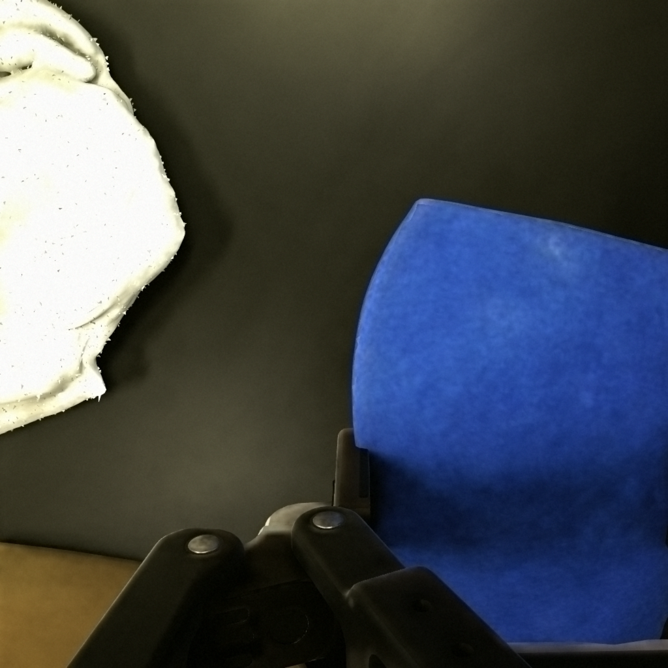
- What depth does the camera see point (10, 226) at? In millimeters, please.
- Close to 232 mm.
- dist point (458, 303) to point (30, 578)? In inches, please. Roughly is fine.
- Best guess: 9 in.
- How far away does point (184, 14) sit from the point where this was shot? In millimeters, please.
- The depth is 246 mm.
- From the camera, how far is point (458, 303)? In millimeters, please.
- Close to 142 mm.
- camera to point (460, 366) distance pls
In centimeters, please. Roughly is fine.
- Maybe 14 cm.
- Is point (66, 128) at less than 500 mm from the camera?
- yes
